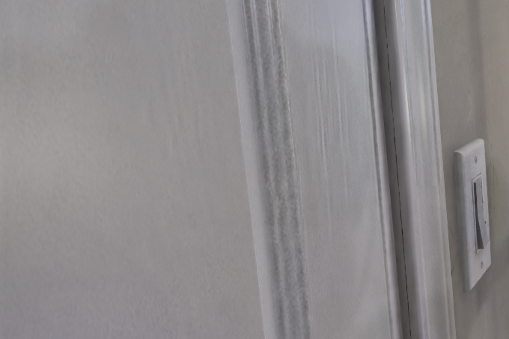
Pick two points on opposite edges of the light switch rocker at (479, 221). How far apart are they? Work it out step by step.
True size ~ 6.1 cm
Opposite edges: (475, 180), (483, 248)
Size in the image = sqrt((483 - 475)**2 + (248 - 180)**2) = 68 px
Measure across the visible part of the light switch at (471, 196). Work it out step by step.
True size ~ 12.3 cm
Opposite edges: (468, 143), (477, 282)
Size in the image = sqrt((477 - 468)**2 + (282 - 143)**2) = 139 px
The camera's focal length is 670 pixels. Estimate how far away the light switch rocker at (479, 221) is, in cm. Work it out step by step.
Distance = focal length * true size / size in the image = 670 * 6.1 / 68 = 60.1 cm
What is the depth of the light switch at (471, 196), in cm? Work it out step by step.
Distance = focal length * true size / size in the image = 670 * 12.3 / 139 = 59.3 cm
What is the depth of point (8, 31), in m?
0.207
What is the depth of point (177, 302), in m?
0.273
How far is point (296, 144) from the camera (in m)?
0.357
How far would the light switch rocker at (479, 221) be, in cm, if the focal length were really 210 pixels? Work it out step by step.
Distance = focal length * true size / size in the image = 210 * 6.1 / 68 = 18.8 cm
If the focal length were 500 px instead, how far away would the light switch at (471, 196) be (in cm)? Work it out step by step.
Distance = focal length * true size / size in the image = 500 * 12.3 / 139 = 44.2 cm
